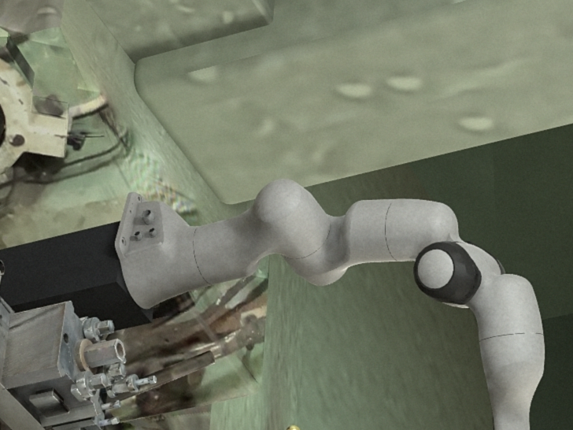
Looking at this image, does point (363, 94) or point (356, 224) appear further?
point (363, 94)

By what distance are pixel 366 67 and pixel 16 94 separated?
773 mm

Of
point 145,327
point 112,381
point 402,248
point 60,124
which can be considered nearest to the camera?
point 112,381

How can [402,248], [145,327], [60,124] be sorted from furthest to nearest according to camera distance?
[145,327]
[60,124]
[402,248]

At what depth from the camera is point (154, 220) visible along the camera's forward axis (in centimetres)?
449.4

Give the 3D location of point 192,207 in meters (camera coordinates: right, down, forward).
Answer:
(-0.217, -0.017, 5.646)

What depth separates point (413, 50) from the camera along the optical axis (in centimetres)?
530.9

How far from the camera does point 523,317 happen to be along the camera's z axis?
4.132 m

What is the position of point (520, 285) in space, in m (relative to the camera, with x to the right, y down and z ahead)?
(0.399, 0.120, 4.153)

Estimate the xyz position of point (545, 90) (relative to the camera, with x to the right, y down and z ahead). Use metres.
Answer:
(0.574, -0.275, 5.393)

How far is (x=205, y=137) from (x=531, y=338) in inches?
64.01

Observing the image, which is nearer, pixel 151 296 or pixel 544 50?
pixel 151 296

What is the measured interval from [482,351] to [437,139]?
4.744 ft

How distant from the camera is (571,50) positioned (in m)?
5.281

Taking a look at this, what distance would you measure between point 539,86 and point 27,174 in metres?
1.146

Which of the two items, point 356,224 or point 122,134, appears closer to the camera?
point 356,224

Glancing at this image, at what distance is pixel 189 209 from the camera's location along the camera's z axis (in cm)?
562.7

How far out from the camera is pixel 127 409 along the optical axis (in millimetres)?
5859

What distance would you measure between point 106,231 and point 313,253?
1.348 ft

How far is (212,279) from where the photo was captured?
4438 millimetres

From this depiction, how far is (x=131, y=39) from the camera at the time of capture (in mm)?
5453

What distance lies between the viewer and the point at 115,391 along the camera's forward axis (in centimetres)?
370.8

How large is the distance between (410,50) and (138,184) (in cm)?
66.9
